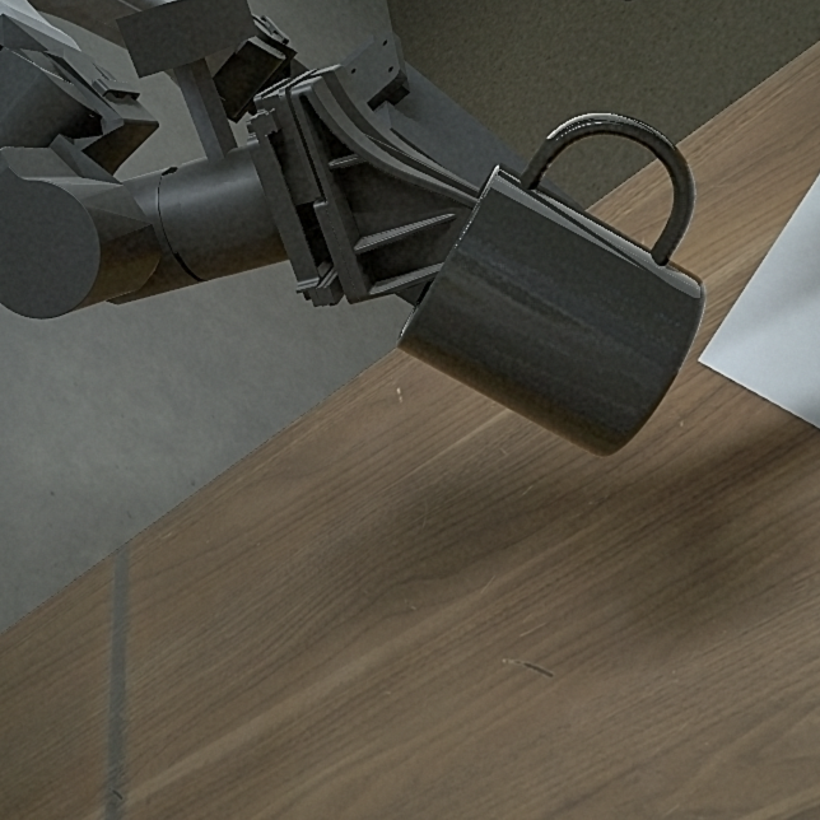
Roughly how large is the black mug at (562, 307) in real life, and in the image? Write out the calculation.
Real size ≈ 12.9 cm
Edge pixels: (508, 408), (659, 132)
Size in the image = √((659 - 508)² + (408 - 132)²) = 315 px
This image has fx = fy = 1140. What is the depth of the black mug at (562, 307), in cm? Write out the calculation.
Distance = focal length · real size / size in the image = 1140 · 12.9 / 315 = 46.7 cm
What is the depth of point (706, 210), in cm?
68.8
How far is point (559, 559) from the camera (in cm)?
64.8
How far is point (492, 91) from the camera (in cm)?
243.6
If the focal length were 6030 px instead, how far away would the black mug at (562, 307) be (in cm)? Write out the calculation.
Distance = focal length · real size / size in the image = 6030 · 12.9 / 315 = 246.9 cm
